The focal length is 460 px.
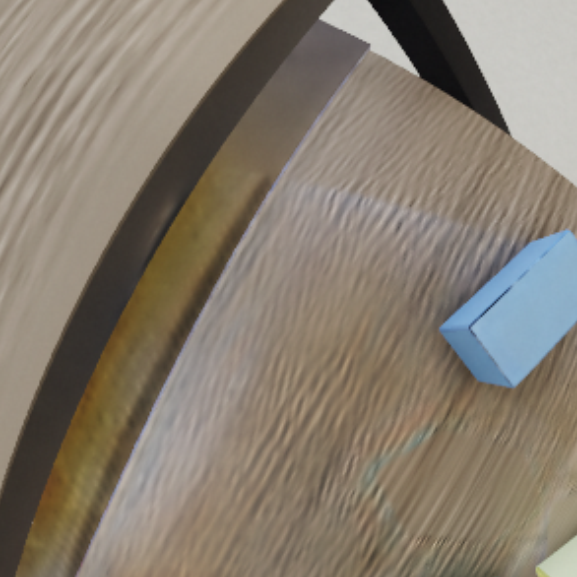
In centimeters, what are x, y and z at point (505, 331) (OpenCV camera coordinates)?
(7.5, 1.4, 14.6)

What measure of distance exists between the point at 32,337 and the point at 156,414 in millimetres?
132

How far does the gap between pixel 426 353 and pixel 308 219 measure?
0.229ft

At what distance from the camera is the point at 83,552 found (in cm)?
15.4

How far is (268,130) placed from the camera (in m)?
0.175

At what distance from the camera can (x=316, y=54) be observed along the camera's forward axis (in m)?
0.180

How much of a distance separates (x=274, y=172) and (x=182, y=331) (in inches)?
2.73

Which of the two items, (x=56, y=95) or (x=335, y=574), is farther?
(x=335, y=574)

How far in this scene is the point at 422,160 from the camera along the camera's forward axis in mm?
182

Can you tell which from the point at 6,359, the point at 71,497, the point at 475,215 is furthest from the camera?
the point at 475,215

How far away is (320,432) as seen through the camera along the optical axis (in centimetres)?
16.8

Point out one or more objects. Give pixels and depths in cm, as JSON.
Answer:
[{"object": "blue block", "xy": [566, 282], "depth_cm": 14.9}]

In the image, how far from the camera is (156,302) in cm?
16.7

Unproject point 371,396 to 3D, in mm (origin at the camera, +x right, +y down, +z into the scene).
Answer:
(32, 41, 170)

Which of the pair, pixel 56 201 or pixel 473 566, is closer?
pixel 56 201

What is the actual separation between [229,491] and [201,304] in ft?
0.239

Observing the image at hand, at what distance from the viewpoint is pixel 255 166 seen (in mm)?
173

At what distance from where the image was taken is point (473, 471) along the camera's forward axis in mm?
168
